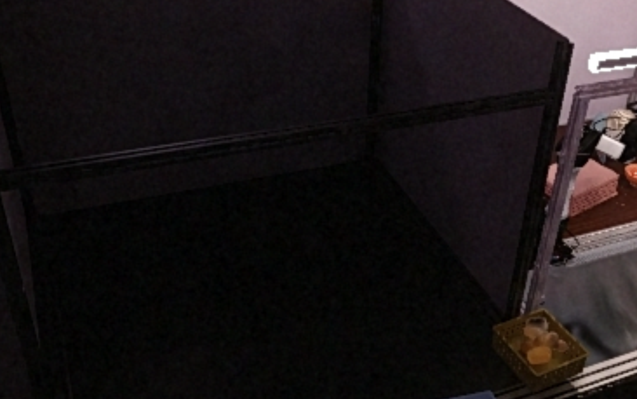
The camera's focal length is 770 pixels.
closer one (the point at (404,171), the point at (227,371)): point at (227,371)
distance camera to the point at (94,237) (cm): 255
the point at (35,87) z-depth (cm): 246
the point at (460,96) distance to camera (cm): 225
